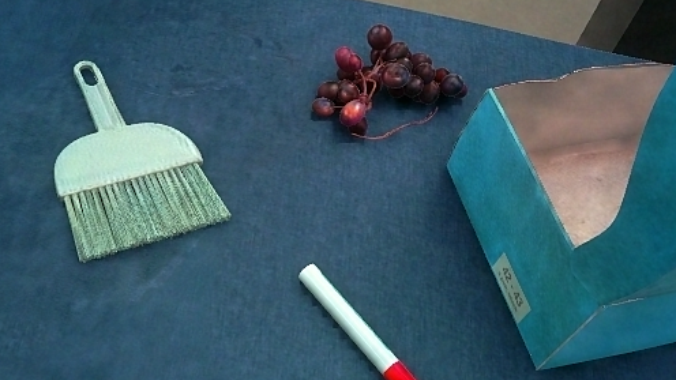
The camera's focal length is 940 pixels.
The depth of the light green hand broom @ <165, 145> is 761mm.
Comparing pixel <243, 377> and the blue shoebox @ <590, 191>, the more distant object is the blue shoebox @ <590, 191>.
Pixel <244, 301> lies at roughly 700mm from the camera.
